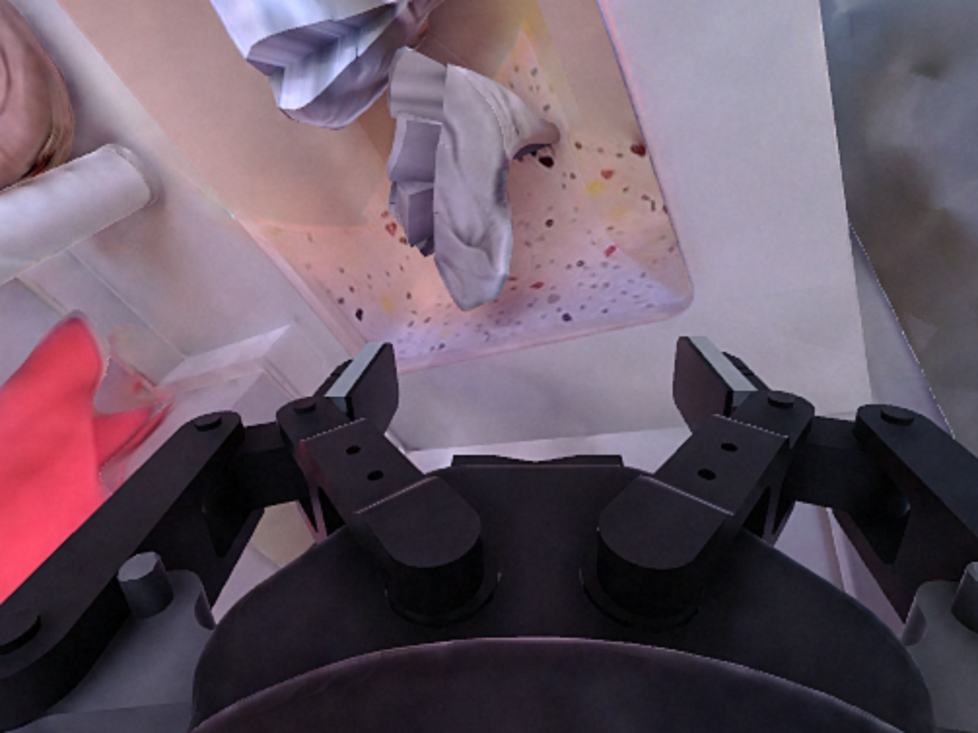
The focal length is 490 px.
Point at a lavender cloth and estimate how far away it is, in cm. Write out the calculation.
Pixel: (430, 152)
Endpoints: (420, 251), (484, 76)
Apparent size = √((484 - 420)² + (251 - 76)²) = 186 px
Actual size ≈ 12.8 cm
Depth = focal length × actual size / apparent size = 490 × 12.8 / 186 = 33.7 cm
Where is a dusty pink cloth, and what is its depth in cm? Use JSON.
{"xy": [6, 111], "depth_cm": 30.6}
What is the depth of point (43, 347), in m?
0.36
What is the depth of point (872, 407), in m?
0.10
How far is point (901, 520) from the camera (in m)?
0.09
